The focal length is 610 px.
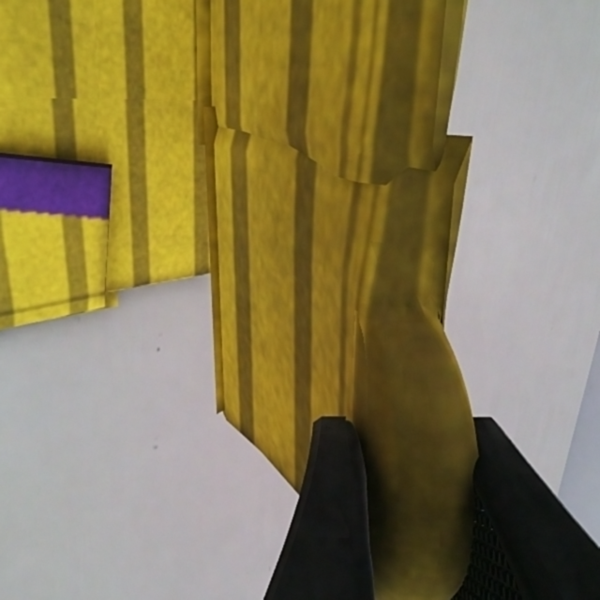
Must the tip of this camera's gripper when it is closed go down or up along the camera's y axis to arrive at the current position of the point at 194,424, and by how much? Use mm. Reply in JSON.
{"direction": "down", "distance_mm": 35}

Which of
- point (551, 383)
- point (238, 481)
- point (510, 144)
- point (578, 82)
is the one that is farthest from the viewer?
point (551, 383)

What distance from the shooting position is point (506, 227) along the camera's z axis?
1.338 ft

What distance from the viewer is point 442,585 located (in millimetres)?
74

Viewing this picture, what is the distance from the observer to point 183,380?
27.2cm

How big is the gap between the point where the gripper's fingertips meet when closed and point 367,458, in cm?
1.1

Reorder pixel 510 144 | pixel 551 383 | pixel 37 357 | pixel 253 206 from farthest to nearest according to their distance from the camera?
pixel 551 383 → pixel 510 144 → pixel 37 357 → pixel 253 206

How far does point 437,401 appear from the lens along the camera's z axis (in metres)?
0.072

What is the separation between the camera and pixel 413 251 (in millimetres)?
83

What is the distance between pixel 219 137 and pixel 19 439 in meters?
0.157

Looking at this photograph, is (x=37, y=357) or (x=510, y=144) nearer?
(x=37, y=357)

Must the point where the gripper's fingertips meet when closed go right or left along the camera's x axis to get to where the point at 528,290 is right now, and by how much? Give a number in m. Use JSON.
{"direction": "right", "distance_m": 0.155}

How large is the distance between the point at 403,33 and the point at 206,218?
17.3cm

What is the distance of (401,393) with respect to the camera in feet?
0.239

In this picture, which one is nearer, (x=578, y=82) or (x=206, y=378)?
(x=206, y=378)

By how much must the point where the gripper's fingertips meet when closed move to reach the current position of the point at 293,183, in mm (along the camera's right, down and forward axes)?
(-15, -44, 23)

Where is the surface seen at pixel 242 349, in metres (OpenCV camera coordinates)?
(-0.013, 0.011, 0.143)

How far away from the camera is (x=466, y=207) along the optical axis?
37.2cm

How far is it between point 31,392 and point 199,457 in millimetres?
92

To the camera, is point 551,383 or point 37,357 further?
point 551,383

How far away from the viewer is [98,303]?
0.743 ft

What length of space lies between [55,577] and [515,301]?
0.340 meters

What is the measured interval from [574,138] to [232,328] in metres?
0.373

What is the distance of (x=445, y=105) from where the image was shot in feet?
0.262

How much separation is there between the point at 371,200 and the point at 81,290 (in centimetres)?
15.9

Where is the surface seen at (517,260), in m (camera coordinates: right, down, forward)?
(0.153, -0.028, 0.431)

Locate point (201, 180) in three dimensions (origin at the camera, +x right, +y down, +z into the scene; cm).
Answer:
(-3.9, -4.7, 24.1)
